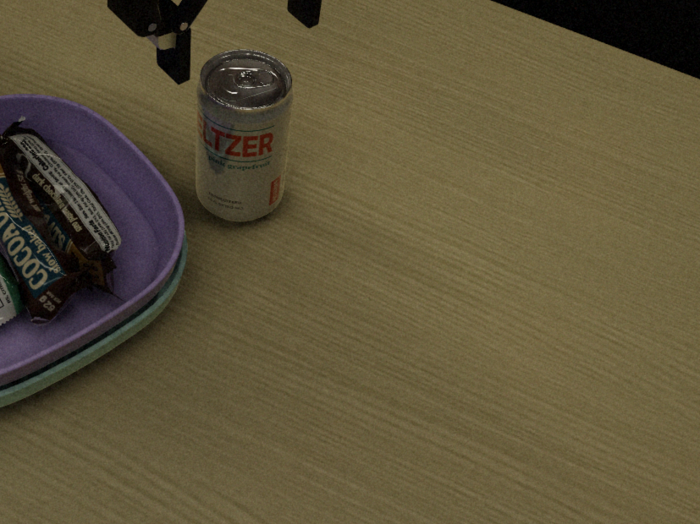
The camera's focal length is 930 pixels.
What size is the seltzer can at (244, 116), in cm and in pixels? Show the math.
Physical span ≈ 11.1 cm
Opposite edges: (243, 221), (245, 49)
Span in the image = √((245 - 243)² + (221 - 49)²) = 172 px
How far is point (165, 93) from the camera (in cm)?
68.0
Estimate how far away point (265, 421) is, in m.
0.515
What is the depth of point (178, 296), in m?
0.562
